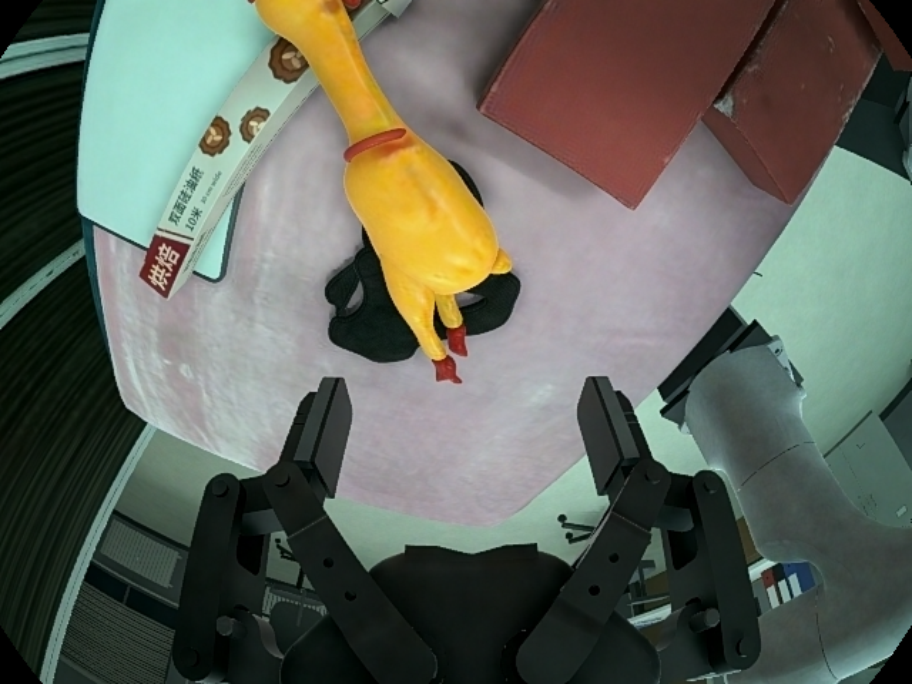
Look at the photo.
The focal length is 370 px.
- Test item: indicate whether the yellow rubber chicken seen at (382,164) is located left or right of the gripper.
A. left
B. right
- A
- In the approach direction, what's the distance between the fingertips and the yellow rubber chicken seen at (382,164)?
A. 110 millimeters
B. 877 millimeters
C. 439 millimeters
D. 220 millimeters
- A
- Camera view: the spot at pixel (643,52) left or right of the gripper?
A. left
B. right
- B
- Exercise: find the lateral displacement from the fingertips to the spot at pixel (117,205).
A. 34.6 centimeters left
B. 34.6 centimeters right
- A
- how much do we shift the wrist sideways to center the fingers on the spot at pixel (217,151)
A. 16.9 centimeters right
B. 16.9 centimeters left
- B
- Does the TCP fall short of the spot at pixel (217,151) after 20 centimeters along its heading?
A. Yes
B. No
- B
